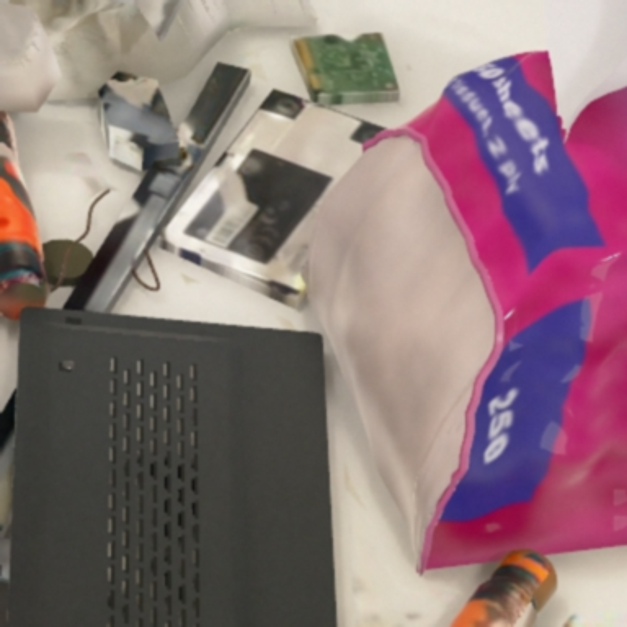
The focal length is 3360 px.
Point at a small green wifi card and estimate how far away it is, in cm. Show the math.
Position in the image: (340, 69)
Edge pixels: (299, 71), (393, 66)
Span in the image = sqrt((393 - 299)^2 + (71 - 66)^2) = 94 px
True span: about 2.7 cm
Distance from the camera = focal length * true span / span in the image = 3360 * 2.7 / 94 = 96.5 cm
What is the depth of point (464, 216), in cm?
80.0
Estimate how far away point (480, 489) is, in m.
0.794
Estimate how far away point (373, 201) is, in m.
0.832
